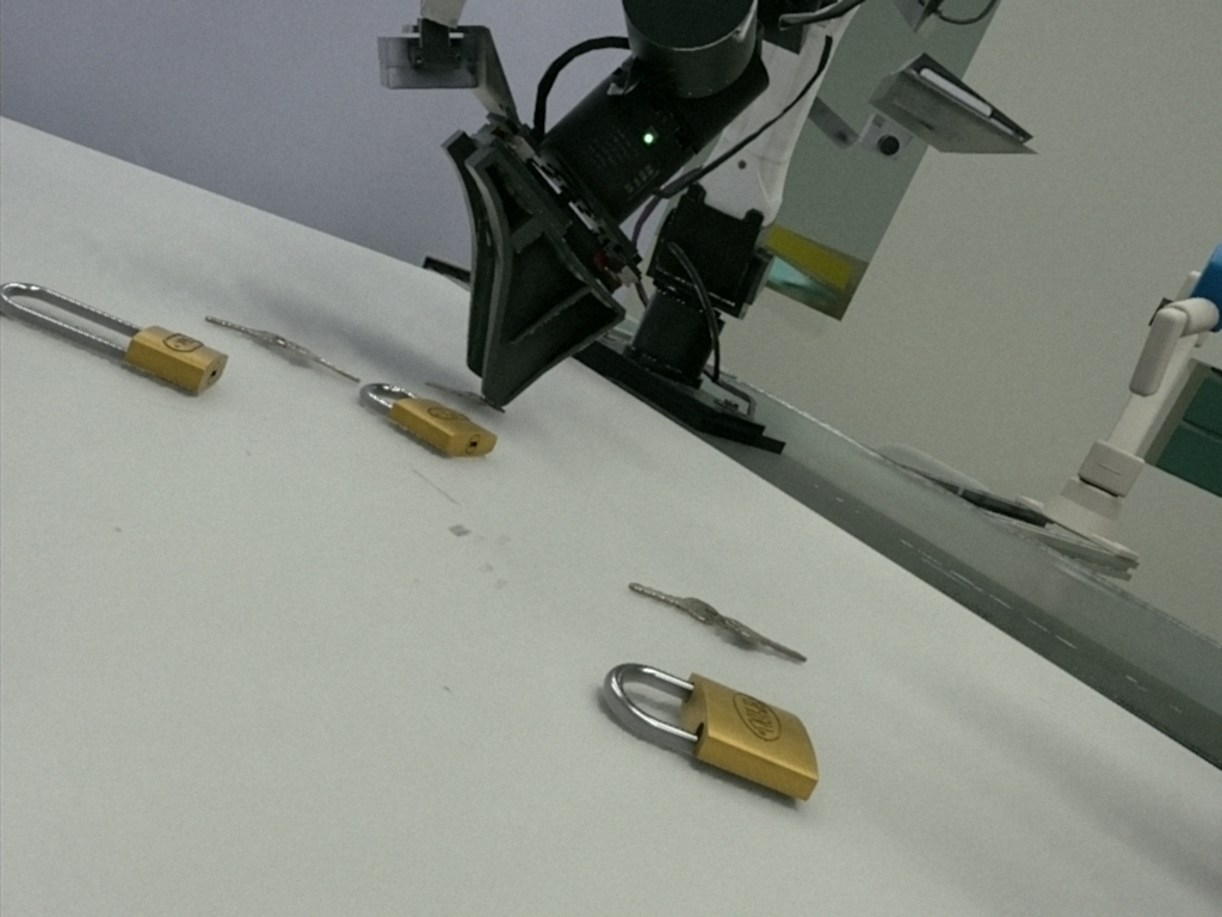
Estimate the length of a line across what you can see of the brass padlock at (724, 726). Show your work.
True size ~ 5.8 cm
Edges: (605, 677), (817, 765)
Size in the image = sqrt((817 - 605)**2 + (765 - 677)**2) = 230 px
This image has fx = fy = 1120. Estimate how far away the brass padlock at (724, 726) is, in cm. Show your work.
Distance from the camera = focal length * true size / size in the image = 1120 * 5.8 / 230 = 28.2 cm
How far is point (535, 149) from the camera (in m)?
0.495
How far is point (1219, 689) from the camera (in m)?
0.778
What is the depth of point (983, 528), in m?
1.079
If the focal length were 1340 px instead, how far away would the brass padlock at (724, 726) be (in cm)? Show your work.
Distance from the camera = focal length * true size / size in the image = 1340 * 5.8 / 230 = 33.8 cm
